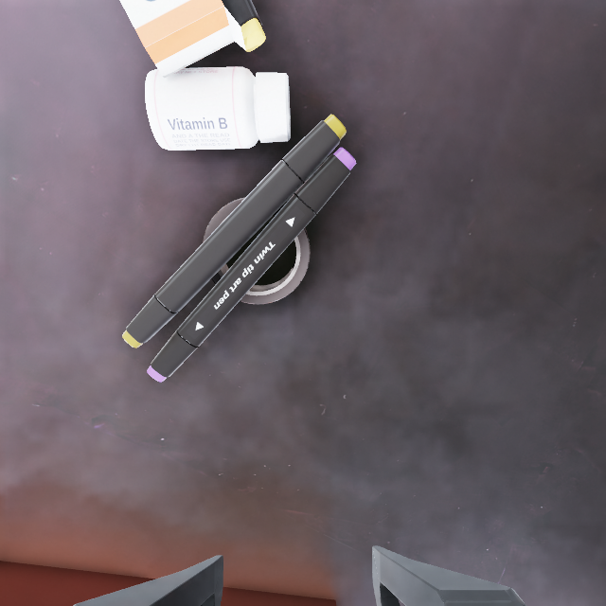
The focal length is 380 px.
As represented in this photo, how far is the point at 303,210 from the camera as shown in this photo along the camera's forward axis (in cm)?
17.9

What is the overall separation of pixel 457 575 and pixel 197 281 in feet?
0.497

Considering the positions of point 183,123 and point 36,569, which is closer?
point 183,123

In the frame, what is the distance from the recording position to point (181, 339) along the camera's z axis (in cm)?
19.6

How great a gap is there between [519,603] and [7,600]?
31.5cm

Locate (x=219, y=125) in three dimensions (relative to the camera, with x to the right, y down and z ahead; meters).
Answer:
(-0.037, -0.078, 0.169)

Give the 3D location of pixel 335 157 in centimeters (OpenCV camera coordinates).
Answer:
(1.5, -6.6, 17.4)

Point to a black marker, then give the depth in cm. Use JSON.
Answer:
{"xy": [214, 305], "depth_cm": 19.1}

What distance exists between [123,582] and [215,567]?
0.624ft

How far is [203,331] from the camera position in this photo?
19.5 cm

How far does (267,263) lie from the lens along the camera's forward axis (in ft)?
0.611

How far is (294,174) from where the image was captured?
0.175 metres

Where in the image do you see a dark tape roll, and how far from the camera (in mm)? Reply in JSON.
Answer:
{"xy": [277, 294], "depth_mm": 204}

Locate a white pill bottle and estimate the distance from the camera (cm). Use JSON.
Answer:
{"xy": [211, 121], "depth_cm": 16.8}

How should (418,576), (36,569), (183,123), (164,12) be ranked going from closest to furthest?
(418,576) → (164,12) → (183,123) → (36,569)

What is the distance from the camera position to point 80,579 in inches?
10.54

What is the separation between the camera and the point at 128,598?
0.093 m

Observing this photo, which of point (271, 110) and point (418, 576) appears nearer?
point (418, 576)

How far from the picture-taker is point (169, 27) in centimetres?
14.5

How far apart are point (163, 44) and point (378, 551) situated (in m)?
0.209
